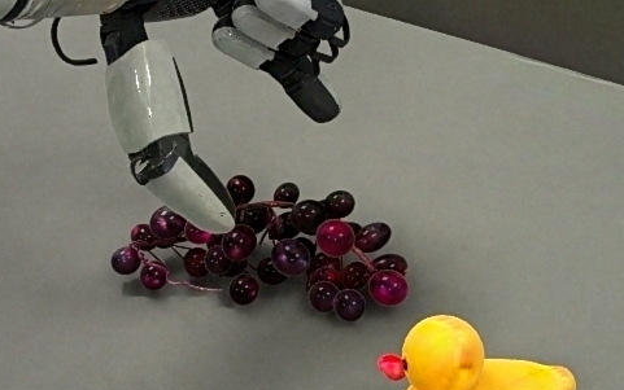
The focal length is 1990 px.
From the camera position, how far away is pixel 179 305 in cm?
108.2

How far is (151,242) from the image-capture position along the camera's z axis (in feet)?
3.570

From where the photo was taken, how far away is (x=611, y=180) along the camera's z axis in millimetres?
1116

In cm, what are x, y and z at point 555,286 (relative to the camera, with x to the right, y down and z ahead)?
(12.9, 4.9, 104.7)

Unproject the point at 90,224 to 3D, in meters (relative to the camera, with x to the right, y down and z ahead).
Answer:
(-0.128, 0.017, 1.156)

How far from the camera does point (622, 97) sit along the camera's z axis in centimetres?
118.2

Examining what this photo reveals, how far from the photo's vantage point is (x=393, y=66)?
124.7cm

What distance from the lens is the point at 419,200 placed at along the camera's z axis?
1128 mm

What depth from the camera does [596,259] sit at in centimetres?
106.0

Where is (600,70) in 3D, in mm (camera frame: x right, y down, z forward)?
(209, -90, 1439)

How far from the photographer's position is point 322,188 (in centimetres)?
115.1

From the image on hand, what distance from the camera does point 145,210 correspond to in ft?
3.804
